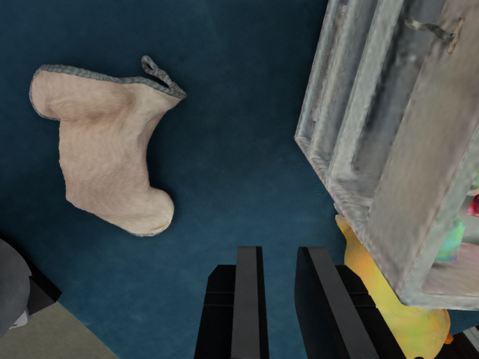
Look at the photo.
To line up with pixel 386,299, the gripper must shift right.
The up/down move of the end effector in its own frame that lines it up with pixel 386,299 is 187 mm down.
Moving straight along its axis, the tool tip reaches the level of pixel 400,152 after 73 mm.
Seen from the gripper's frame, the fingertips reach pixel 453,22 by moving 72 mm to the right, 70 mm up and 70 mm forward.
